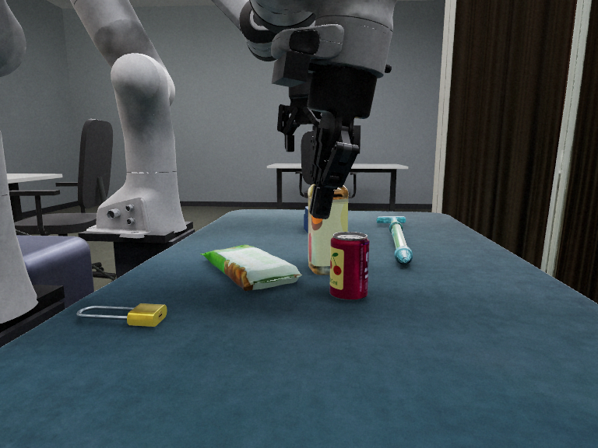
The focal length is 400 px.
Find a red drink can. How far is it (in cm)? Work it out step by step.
Position in the image: (347, 246)
Opposite edges: (349, 300), (350, 231)
Apparent size = √((350 - 349)² + (300 - 231)²) = 69 px
Actual size ≈ 9.7 cm
Depth = focal length · actual size / apparent size = 400 · 9.7 / 69 = 56.2 cm
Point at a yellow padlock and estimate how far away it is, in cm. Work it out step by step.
Position in the image: (137, 316)
Opposite edges: (77, 311), (165, 315)
Apparent size = √((165 - 77)² + (315 - 311)²) = 88 px
Actual size ≈ 10.5 cm
Depth = focal length · actual size / apparent size = 400 · 10.5 / 88 = 47.7 cm
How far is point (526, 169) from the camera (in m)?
1.333
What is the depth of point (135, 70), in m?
0.785
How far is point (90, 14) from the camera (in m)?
0.823
